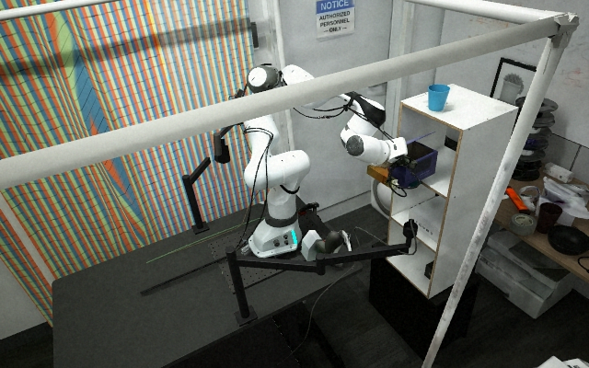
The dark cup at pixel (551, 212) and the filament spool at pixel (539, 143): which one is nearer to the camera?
the dark cup
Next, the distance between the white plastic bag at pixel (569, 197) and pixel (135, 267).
~2.05 m
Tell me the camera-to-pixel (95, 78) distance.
~1.79 m
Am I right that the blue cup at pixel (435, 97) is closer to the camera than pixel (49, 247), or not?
yes
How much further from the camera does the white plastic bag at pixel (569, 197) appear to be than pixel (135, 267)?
~0.30 m
